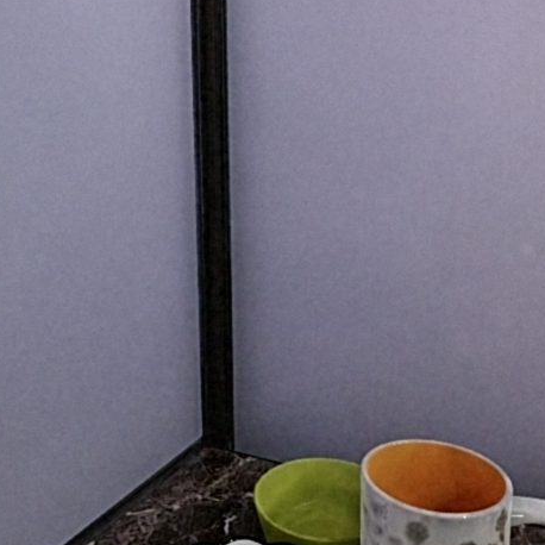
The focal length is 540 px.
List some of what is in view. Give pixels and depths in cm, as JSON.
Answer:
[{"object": "white patterned mug", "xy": [453, 517], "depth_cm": 29.9}]

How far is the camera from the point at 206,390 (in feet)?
2.22

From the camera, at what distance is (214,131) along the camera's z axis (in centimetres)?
61.4

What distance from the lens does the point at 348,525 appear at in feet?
1.53

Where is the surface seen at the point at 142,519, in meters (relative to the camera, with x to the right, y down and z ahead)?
(-0.118, 0.222, 0.491)

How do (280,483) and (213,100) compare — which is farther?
(213,100)

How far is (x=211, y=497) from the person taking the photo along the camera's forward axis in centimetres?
52.4

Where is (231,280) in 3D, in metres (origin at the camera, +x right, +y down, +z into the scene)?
(-0.052, 0.009, 0.669)

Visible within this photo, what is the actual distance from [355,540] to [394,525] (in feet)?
0.28

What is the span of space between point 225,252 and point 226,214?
46 mm

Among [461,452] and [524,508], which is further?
[461,452]

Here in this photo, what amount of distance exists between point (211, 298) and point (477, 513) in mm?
409

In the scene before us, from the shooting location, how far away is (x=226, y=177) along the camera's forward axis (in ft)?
2.10

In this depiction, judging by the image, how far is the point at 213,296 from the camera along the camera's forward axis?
650 mm

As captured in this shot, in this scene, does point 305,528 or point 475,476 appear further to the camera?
point 305,528

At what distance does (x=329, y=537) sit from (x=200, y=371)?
10.83 inches

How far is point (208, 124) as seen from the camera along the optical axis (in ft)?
2.02

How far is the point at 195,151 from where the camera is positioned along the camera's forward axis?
2.067ft
